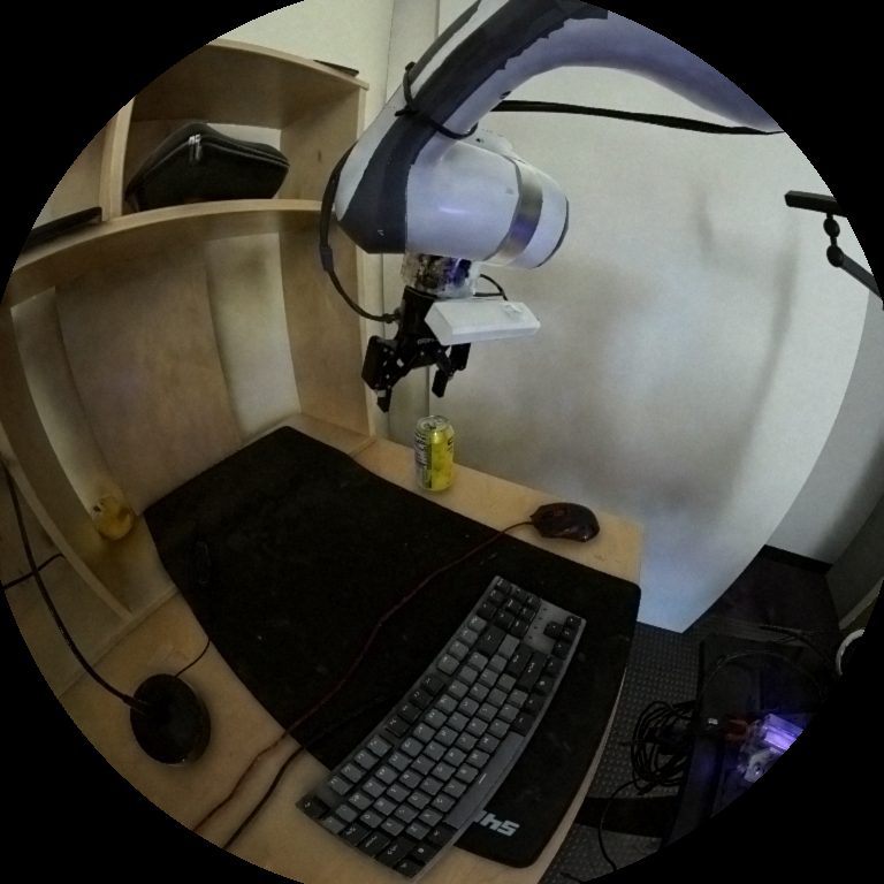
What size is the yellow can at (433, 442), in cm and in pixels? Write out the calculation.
True size ≈ 12.9 cm
Edge pixels: (433, 415), (433, 491)
Size in pixels = 491 − 415 = 76 px
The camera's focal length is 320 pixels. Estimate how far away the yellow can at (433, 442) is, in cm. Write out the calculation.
Depth = focal length × true size ÷ size in pixels = 320 × 12.9 ÷ 76 = 54.3 cm
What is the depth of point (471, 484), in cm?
57.9
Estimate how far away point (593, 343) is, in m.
0.68
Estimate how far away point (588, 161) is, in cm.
46.5
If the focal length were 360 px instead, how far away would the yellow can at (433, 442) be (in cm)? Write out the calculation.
Depth = focal length × true size ÷ size in pixels = 360 × 12.9 ÷ 76 = 61.1 cm
